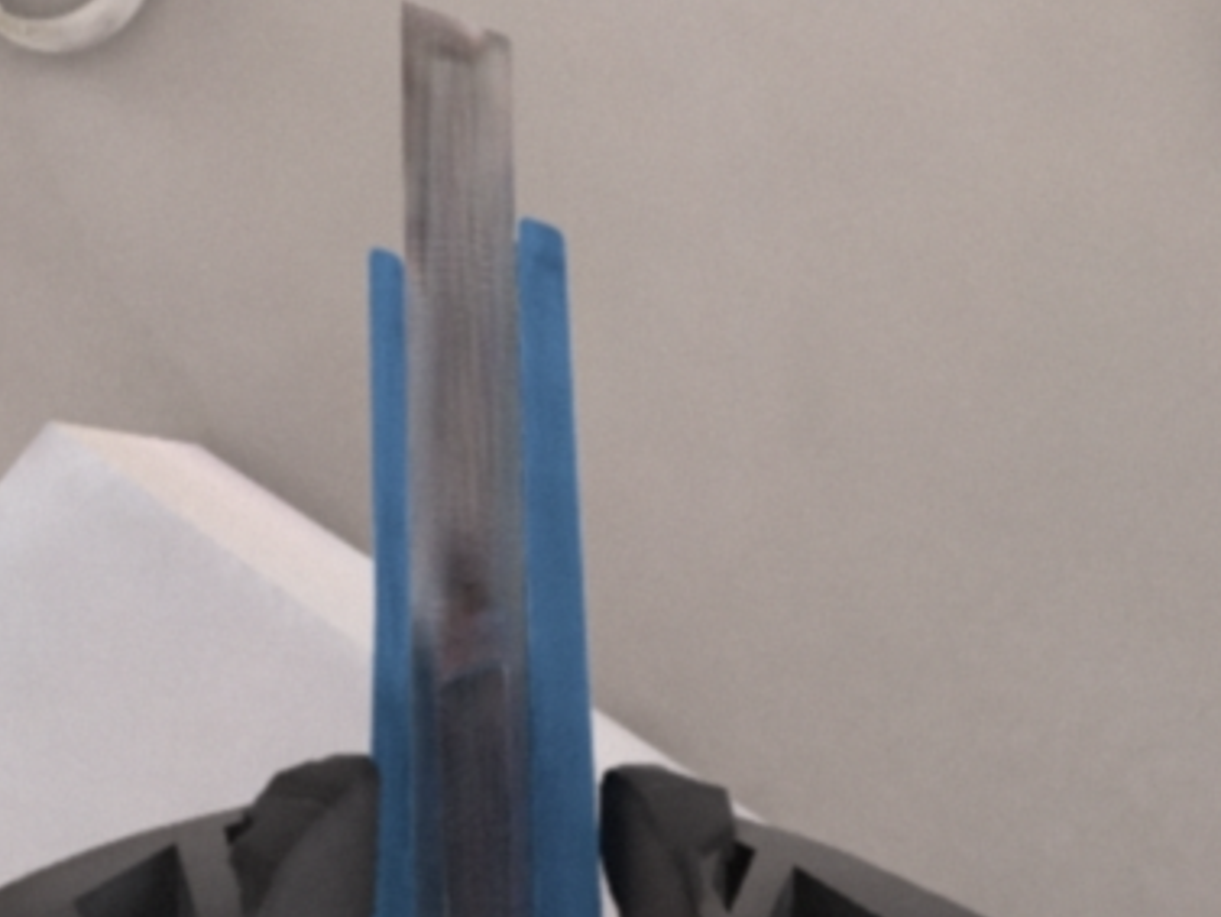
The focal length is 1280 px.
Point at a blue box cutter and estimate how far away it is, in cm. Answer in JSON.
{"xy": [448, 445], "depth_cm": 11.1}
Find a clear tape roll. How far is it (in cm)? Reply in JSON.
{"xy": [105, 8], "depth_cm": 29.6}
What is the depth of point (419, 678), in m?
0.109
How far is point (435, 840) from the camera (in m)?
0.107
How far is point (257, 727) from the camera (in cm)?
17.7
